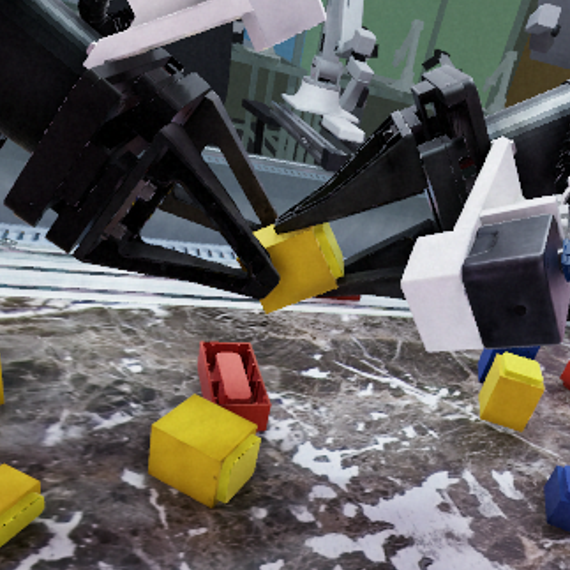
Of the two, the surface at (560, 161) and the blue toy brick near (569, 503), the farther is the blue toy brick near (569, 503).
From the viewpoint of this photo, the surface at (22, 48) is twenty-two centimetres away.
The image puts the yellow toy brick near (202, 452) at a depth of twenty-four centimetres.
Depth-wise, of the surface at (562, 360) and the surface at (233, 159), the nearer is the surface at (233, 159).
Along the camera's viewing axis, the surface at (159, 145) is twenty centimetres out.
